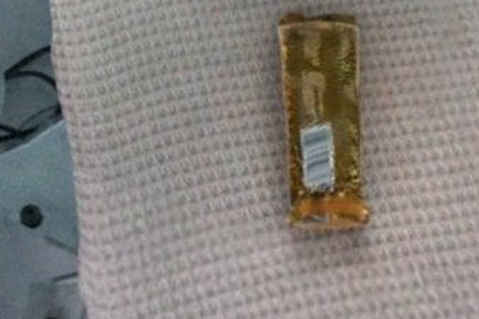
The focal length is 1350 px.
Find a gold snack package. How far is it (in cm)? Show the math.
Position in the image: (329, 102)
Edge pixels: (286, 121), (359, 118)
Apparent span = sqrt((359 - 286)^2 + (121 - 118)^2) = 73 px
Physical span ≈ 4.8 cm
Distance from the camera = focal length * physical span / apparent span = 1350 * 4.8 / 73 = 88.8 cm
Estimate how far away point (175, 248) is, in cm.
88.3
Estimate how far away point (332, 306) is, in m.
0.868
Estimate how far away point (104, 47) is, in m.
0.967
